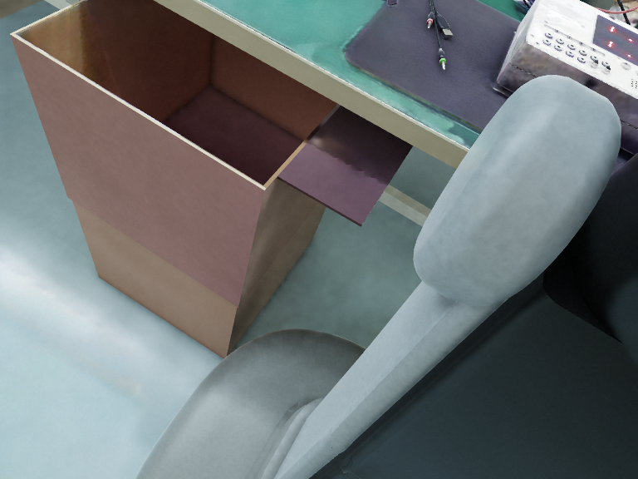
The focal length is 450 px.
point <614, 293>–the black headset cable at pixel <438, 20> distance (mm): 522
point <151, 255> camera depth (mm): 829
the black headset cable at pixel <438, 20> depth from viewpoint (mm): 623
distance from point <191, 131> to point <151, 255> (mm): 292
point <509, 137> range from camera (mm): 218
point <80, 37>/point <530, 165> farther from lens: point <80, 37>
depth reading for point <614, 293> (mm): 216
3D dist point <80, 37> to point <443, 323> (mm): 651
